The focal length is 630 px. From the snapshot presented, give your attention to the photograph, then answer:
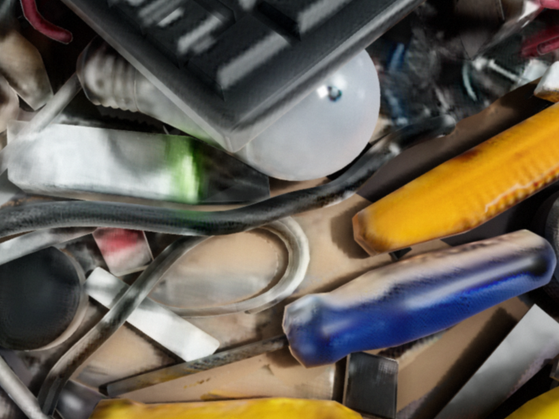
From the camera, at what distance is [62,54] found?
0.791 feet

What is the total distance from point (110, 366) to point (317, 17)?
136mm

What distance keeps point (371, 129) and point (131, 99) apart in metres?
0.08

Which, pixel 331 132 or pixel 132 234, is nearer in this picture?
pixel 331 132

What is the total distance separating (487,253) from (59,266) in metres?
0.14

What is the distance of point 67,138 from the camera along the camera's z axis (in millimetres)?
216

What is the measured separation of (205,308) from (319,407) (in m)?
0.05

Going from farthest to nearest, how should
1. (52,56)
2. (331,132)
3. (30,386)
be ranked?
(52,56) → (30,386) → (331,132)

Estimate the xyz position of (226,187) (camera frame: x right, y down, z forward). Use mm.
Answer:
(-18, -8, 217)

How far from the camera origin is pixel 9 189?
0.23 meters

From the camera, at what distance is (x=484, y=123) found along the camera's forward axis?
0.821ft

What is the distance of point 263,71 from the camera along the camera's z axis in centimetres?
17.0

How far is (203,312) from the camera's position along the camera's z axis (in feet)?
0.71

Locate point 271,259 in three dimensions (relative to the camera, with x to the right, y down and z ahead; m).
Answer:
(-0.003, 0.018, 0.229)

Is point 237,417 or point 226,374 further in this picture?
point 226,374

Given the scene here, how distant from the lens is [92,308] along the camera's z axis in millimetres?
221

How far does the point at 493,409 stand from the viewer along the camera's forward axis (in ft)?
0.70
